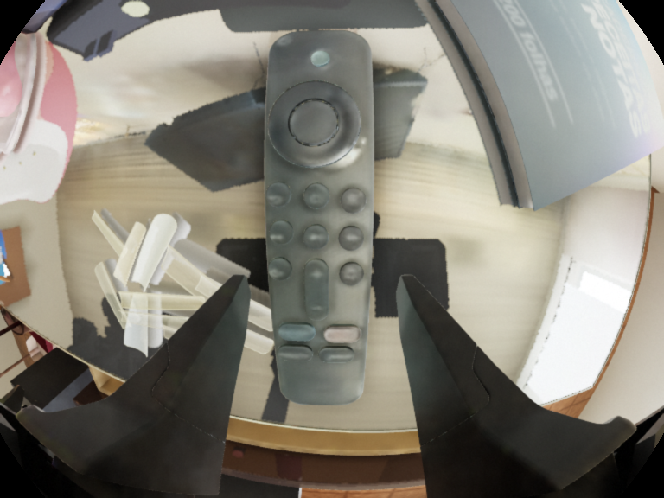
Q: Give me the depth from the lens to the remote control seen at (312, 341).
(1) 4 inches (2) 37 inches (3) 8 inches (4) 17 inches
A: 1
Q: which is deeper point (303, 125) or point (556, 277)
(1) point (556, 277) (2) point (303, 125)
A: 1
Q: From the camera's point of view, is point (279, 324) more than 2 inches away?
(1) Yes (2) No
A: 1
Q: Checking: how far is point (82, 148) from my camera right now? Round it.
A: 4 inches
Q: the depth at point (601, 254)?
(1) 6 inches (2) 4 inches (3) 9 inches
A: 2
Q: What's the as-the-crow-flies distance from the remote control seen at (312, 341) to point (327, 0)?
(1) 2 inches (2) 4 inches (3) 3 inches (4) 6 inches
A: 4
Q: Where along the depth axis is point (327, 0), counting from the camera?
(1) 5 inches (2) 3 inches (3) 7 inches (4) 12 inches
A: 2
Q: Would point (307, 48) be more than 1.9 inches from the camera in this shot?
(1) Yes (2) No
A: 1
